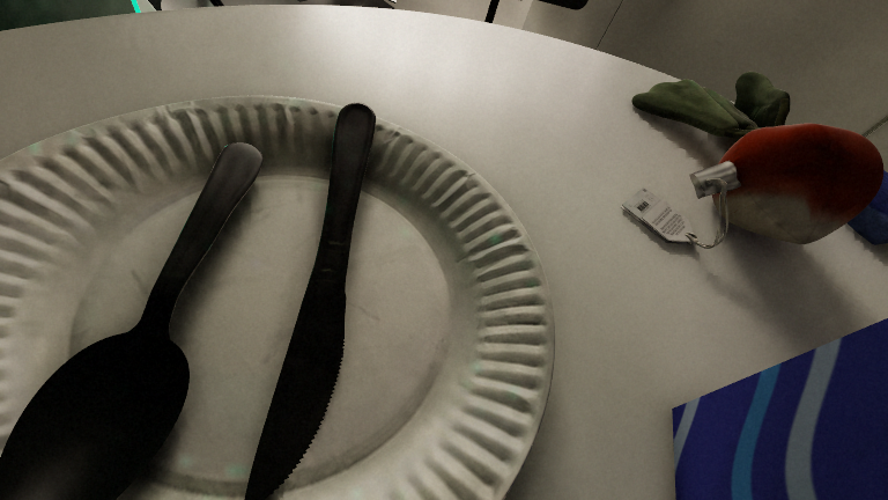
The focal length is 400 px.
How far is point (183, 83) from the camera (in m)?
0.227
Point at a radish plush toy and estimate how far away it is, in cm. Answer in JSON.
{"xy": [760, 193], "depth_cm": 23.1}
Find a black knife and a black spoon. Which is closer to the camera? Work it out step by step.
Black knife: at (349, 161), depth ≈ 19.9 cm
Black spoon: at (127, 391), depth ≈ 13.0 cm
Comparison: 13.0 < 19.9
Closer: black spoon
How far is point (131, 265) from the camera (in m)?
0.156
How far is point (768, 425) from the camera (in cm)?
12.8
